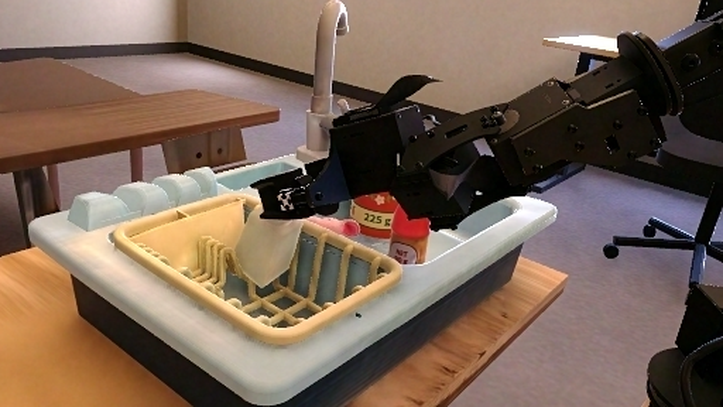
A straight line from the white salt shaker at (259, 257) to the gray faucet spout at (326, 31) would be 25.8cm long.
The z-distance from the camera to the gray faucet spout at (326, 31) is 59.1cm.
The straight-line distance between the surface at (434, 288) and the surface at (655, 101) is 18.6cm.
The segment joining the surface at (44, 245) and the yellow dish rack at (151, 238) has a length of 7.4cm.
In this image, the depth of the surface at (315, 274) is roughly 46.3cm.
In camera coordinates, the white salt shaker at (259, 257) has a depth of 44.7cm.
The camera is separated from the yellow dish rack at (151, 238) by 43.6cm.
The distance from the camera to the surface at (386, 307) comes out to 38.5cm.
